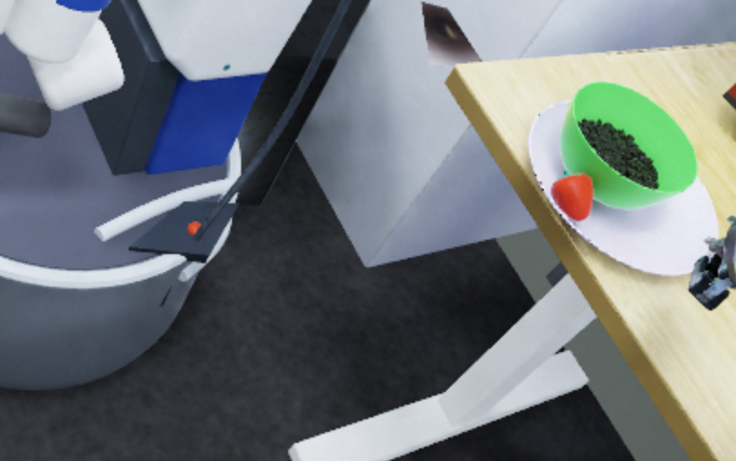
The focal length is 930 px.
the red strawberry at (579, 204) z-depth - 98.3 cm
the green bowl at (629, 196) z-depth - 99.5 cm
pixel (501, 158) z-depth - 106.5 cm
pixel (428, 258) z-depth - 204.0 cm
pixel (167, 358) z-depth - 163.2 cm
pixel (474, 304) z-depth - 201.6 cm
